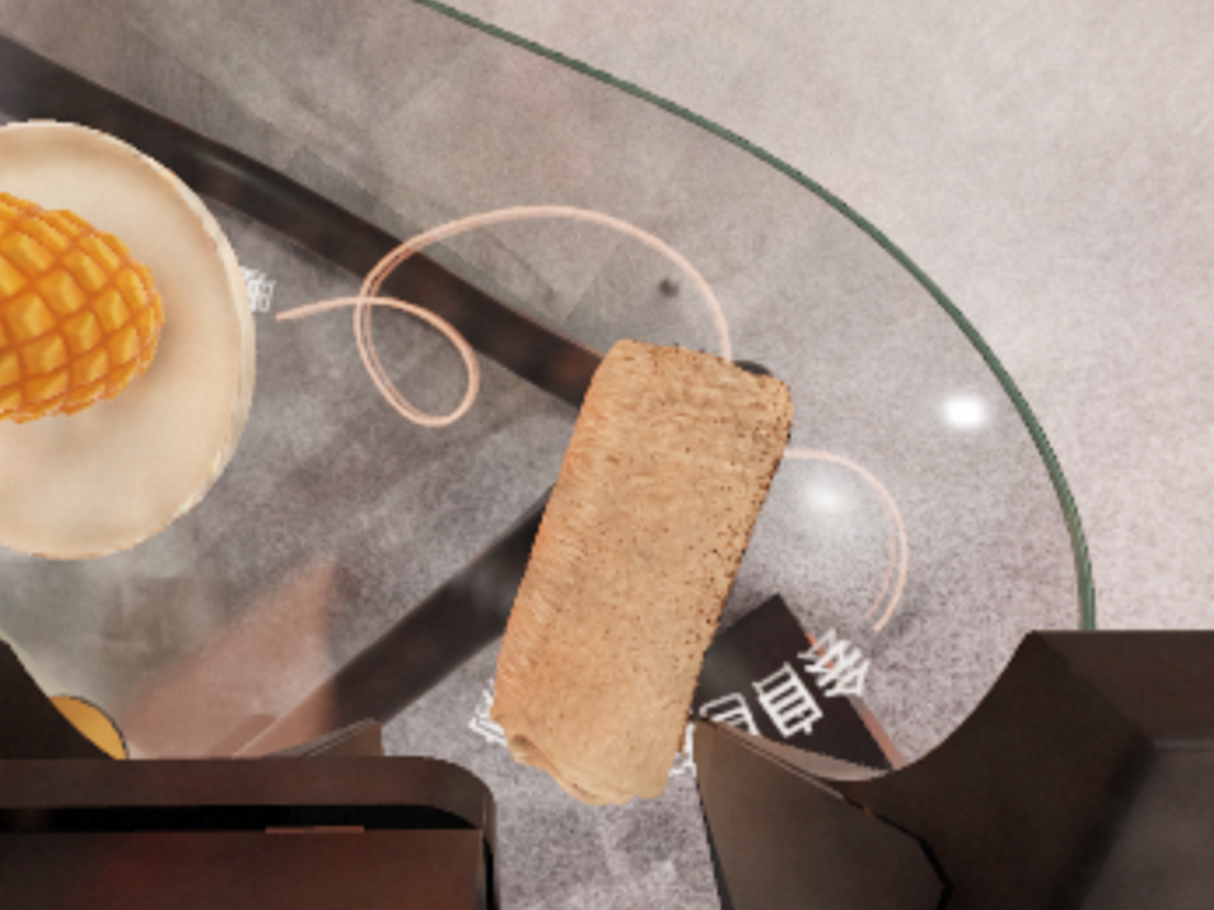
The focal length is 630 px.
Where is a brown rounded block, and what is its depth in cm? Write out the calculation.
Location: (565, 652)
Edges: (562, 787), (708, 354)
Size in pixels = sqrt((708 - 562)**2 + (787 - 354)**2) = 457 px
True size ~ 16.8 cm
Distance from the camera = focal length * true size / size in pixels = 630 * 16.8 / 457 = 23.2 cm
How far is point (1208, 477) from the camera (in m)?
0.619
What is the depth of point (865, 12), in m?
0.613
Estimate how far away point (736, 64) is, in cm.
62.9
